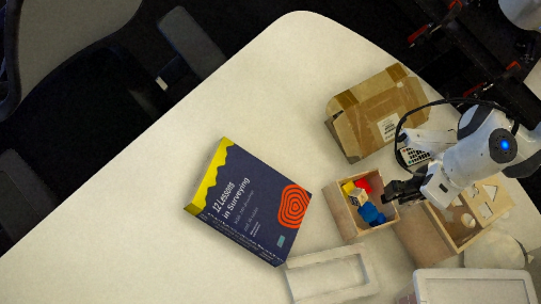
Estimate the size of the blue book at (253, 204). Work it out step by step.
Actual size ≈ 24.7 cm
Endpoints: (201, 171), (297, 232)
Size in pixels = √((297 − 201)² + (232 − 171)²) = 114 px
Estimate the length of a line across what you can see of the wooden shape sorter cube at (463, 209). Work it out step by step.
Actual size ≈ 28.4 cm
Endpoints: (404, 247), (502, 185)
Size in pixels = √((502 − 404)² + (247 − 185)²) = 116 px
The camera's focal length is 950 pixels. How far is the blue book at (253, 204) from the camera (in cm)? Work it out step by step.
Distance from the camera = focal length × actual size / size in pixels = 950 × 24.7 / 114 = 205.8 cm
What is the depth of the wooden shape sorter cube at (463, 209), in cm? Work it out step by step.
Distance from the camera = focal length × actual size / size in pixels = 950 × 28.4 / 116 = 232.6 cm
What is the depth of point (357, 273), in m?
2.118
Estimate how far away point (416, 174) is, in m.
1.940
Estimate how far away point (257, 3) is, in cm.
333.8
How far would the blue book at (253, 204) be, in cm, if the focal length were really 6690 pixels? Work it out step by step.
Distance from the camera = focal length × actual size / size in pixels = 6690 × 24.7 / 114 = 1449.5 cm
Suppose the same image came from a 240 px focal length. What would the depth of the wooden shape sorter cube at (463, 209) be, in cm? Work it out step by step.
Distance from the camera = focal length × actual size / size in pixels = 240 × 28.4 / 116 = 58.8 cm
